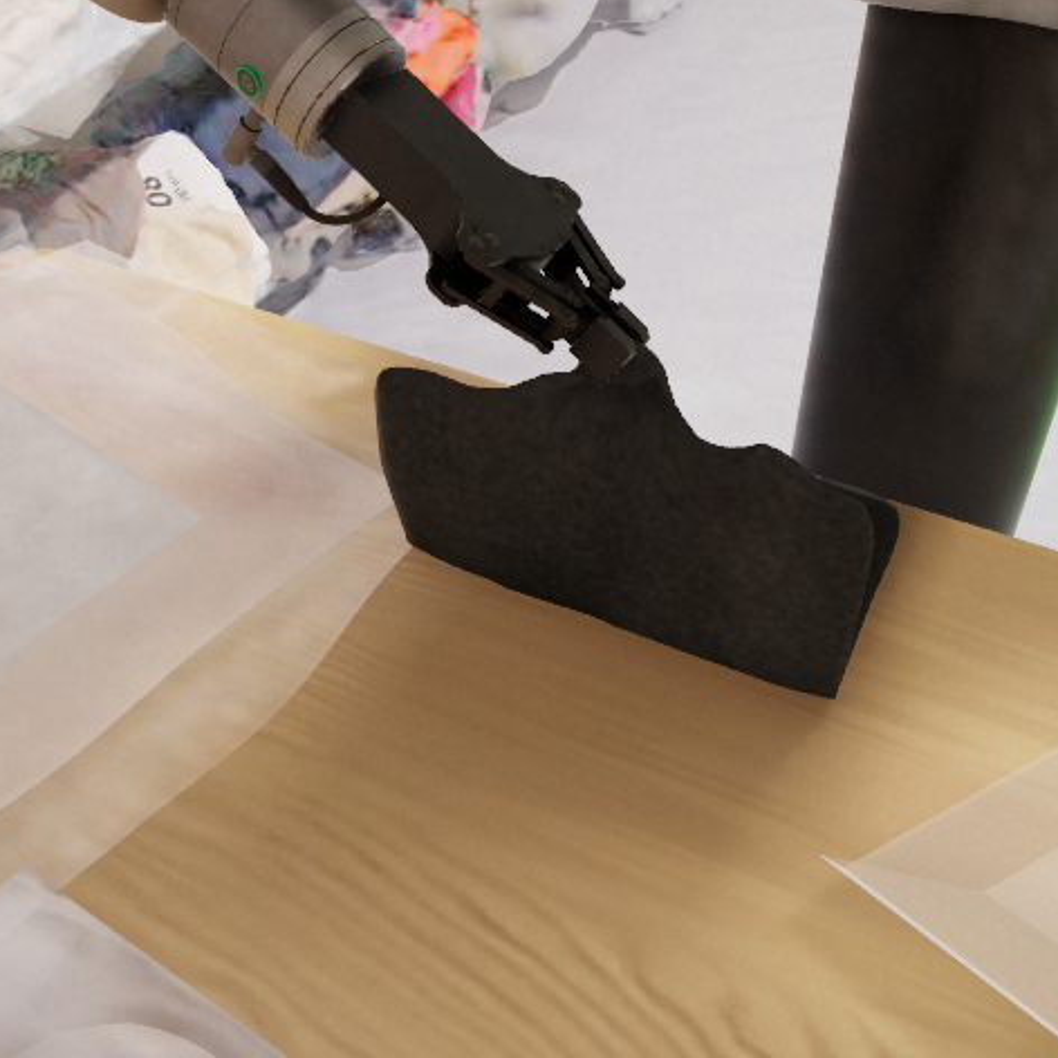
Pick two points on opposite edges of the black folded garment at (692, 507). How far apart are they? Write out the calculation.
Actual size ≈ 21.3 cm
Edges: (374, 393), (882, 576)
Size in pixels = √((882 − 374)² + (576 − 393)²) = 540 px
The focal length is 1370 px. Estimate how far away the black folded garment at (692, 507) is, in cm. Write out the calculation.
Depth = focal length × actual size / size in pixels = 1370 × 21.3 / 540 = 54.0 cm
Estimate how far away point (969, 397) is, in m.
0.681
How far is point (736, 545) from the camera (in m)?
0.534
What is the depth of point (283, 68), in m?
0.518
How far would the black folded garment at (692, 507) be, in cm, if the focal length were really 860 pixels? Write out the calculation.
Depth = focal length × actual size / size in pixels = 860 × 21.3 / 540 = 33.9 cm
